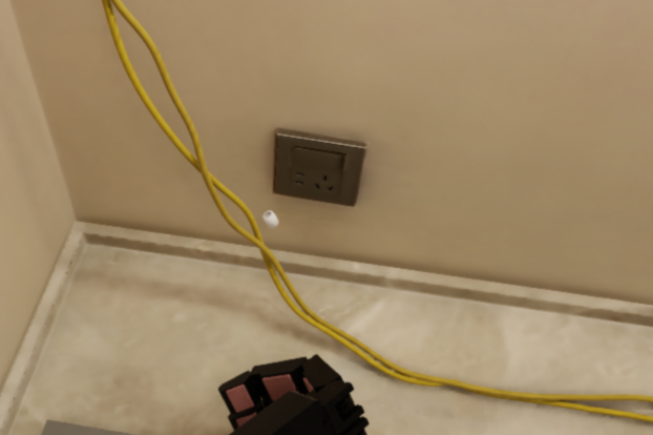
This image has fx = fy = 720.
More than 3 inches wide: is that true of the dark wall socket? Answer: Yes.
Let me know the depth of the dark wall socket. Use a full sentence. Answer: The dark wall socket has a depth from the camera of 29.4 inches.
